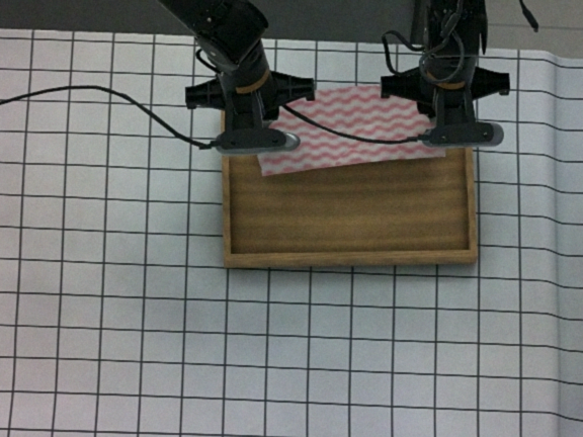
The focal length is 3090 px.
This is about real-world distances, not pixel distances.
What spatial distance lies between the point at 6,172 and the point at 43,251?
0.349ft

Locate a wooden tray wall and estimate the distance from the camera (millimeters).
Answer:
(305, 257), 3523 millimeters

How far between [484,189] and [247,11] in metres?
0.427

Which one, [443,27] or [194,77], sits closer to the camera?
[443,27]

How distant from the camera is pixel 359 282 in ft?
11.614

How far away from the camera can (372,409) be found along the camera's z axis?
3.490m

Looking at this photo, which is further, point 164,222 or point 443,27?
point 164,222

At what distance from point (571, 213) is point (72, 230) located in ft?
1.901

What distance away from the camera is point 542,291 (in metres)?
3.540

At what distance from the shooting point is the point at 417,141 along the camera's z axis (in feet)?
11.182

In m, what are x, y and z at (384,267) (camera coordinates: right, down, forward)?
(0.106, 0.056, 3.548)

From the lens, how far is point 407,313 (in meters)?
3.529

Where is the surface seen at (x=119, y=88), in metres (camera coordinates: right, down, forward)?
(-0.201, -0.152, 3.617)

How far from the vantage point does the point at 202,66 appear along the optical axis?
3629 millimetres

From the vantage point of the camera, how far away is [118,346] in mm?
3508

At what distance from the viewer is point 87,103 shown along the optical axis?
3.610 meters

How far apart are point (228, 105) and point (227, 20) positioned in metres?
0.132
